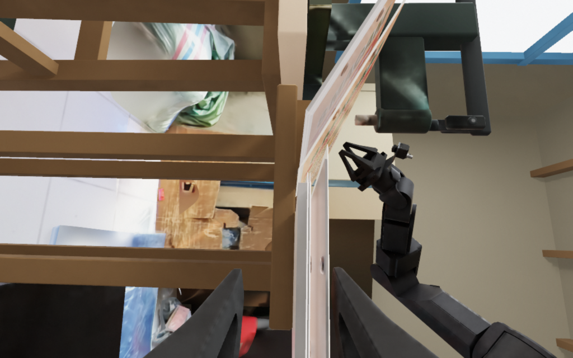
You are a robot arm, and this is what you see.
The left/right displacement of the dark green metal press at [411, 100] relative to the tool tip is 19.6 centimeters right.
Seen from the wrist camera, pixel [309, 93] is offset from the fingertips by 3.8 centimeters right.
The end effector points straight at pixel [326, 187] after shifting 1.5 centimeters right and 3.0 centimeters up.
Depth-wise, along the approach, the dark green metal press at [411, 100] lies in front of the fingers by 37.5 centimeters.
